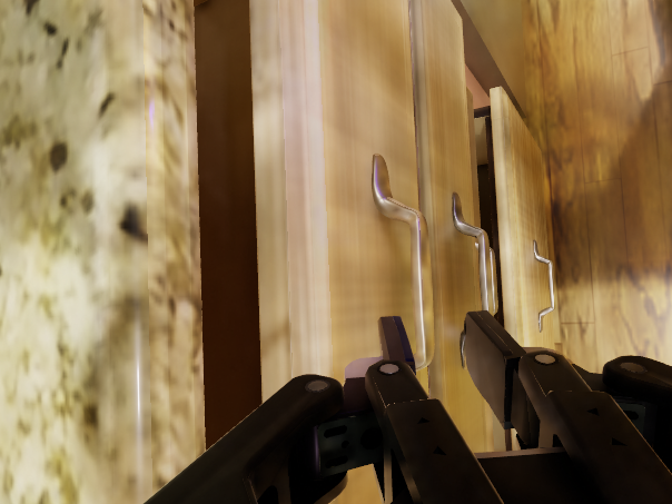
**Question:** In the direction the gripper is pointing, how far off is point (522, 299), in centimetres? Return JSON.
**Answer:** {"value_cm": 38.8}

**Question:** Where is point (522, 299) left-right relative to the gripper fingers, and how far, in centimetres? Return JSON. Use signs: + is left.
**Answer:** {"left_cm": -18.5}

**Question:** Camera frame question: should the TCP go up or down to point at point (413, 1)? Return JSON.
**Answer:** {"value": "up"}

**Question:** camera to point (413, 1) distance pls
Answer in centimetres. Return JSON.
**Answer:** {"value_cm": 32.0}

